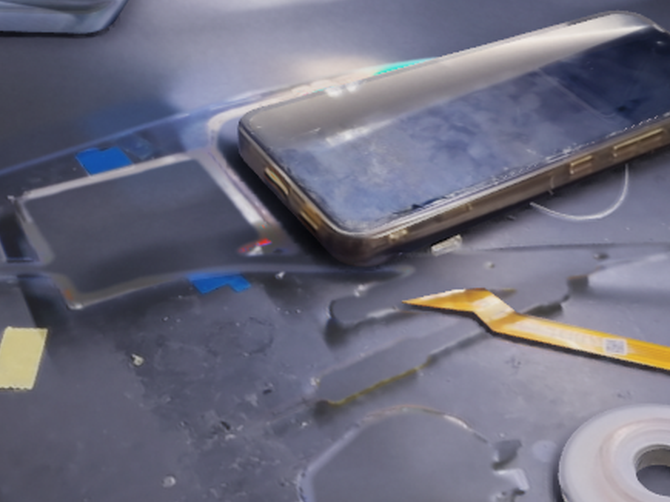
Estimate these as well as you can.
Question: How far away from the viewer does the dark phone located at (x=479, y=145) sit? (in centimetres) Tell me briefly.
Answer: Looks like 43.7 centimeters.

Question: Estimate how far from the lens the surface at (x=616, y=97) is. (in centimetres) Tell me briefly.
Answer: Depth: 45.8 centimeters.

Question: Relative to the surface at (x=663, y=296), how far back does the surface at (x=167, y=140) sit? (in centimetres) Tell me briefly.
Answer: Around 6.1 centimeters deeper.

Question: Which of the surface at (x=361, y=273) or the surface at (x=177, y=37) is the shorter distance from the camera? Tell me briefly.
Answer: Going with the surface at (x=361, y=273).

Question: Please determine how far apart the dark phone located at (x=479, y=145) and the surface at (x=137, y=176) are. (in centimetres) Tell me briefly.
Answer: Roughly 11.3 centimeters in a straight line.

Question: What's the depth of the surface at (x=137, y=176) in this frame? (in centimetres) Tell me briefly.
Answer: Maybe 44.6 centimeters.

